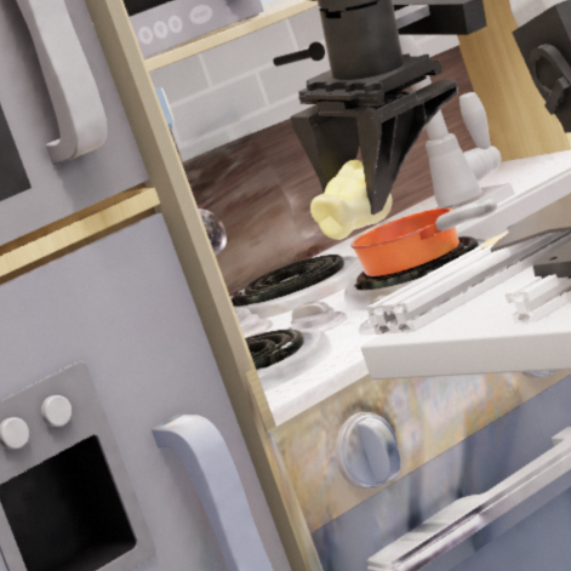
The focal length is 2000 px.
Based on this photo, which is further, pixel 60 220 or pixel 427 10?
pixel 427 10

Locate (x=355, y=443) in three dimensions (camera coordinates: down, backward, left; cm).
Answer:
(11.2, -141.9, -5.0)

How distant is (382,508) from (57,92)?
1.297ft

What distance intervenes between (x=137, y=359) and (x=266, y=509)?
0.15 m

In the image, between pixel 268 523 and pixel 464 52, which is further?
pixel 464 52

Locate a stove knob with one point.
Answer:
(323, 310)

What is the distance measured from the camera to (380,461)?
4.649 ft

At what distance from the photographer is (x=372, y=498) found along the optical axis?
1437mm

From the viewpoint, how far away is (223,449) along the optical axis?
1.32 metres

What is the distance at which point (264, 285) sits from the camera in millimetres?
1749

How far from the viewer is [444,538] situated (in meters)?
1.43

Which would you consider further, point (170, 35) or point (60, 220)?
point (170, 35)

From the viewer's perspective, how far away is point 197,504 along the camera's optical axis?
135.3 cm

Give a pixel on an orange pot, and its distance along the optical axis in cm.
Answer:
(435, 235), 159.5 cm

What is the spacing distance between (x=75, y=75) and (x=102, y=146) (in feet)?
0.24

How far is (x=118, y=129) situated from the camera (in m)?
1.34

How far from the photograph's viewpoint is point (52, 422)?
1276 millimetres

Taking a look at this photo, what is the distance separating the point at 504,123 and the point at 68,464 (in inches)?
33.58

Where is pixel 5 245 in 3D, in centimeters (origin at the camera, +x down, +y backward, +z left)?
(-2.6, -131.9, 18.4)

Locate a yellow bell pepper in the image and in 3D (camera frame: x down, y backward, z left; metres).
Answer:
(330, 211), at (-0.057, -1.534, -0.034)
